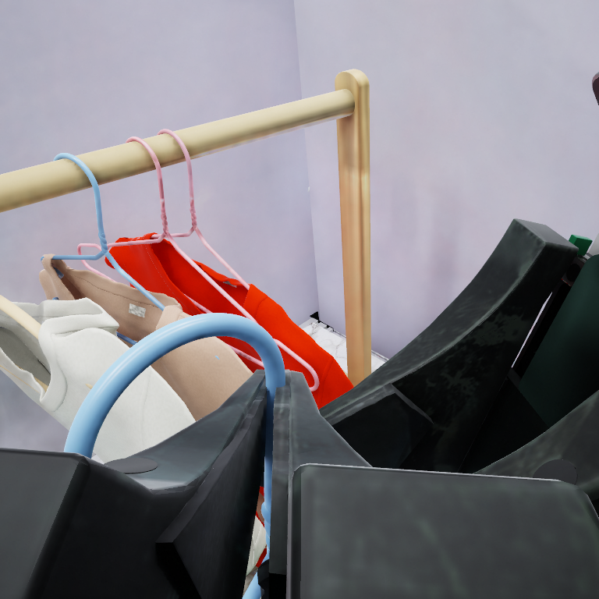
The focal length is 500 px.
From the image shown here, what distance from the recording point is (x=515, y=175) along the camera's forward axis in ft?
2.364

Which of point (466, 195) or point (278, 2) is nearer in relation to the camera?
point (466, 195)

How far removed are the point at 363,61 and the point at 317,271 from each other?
0.481 metres

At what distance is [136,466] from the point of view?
0.072 meters

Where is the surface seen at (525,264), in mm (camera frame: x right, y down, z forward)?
(67, -10, 148)

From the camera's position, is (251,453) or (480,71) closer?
(251,453)

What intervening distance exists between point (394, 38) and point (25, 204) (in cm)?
59.6

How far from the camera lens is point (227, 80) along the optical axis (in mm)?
843

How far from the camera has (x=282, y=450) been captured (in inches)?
3.54

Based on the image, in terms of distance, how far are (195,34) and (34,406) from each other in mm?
651

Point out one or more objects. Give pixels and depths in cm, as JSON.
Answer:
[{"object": "wooden clothes rack", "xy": [356, 210], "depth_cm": 66.3}, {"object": "blue hanger", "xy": [185, 331], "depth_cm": 10.0}, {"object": "beige hanger", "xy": [30, 324], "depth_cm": 43.2}, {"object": "pink hanger", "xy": [178, 140], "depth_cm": 48.3}]

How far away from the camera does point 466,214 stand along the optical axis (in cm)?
80.8

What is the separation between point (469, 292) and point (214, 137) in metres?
0.404

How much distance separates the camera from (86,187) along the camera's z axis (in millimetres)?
463

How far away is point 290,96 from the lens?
0.944 metres

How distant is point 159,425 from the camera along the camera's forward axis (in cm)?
42.3

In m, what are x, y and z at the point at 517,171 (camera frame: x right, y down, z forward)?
(0.312, -0.183, 0.715)

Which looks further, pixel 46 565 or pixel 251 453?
pixel 251 453
